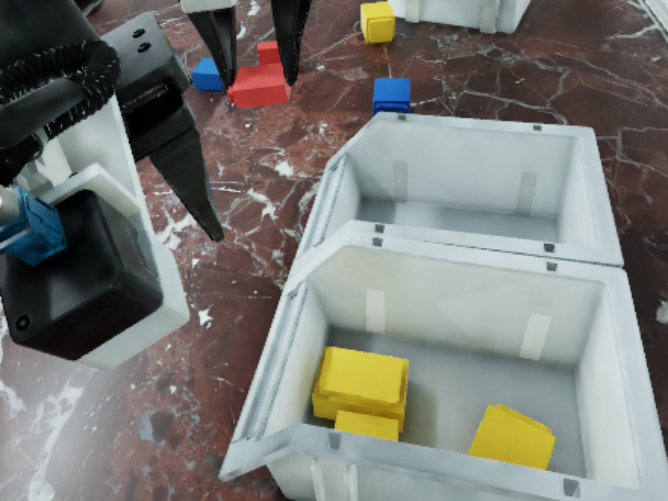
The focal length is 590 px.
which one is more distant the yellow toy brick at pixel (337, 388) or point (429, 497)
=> the yellow toy brick at pixel (337, 388)
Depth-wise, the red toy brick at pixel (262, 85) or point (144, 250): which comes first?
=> point (144, 250)
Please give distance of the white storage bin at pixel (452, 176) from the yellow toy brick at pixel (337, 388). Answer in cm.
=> 18.1 cm
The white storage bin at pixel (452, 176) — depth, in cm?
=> 43.4 cm
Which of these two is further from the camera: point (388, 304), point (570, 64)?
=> point (570, 64)
